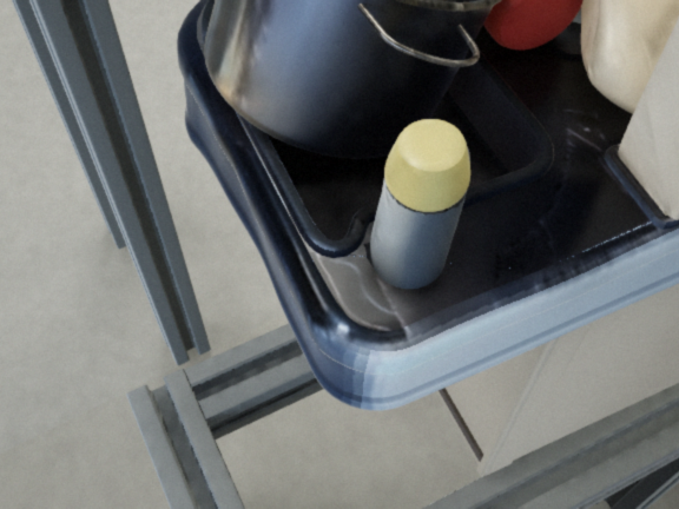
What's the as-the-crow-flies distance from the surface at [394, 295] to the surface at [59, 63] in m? About 0.313 metres
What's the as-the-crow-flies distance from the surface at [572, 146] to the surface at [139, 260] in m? About 0.443 metres
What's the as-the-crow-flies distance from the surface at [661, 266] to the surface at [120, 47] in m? About 0.341 metres
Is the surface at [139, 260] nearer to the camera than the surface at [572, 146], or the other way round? The surface at [572, 146]
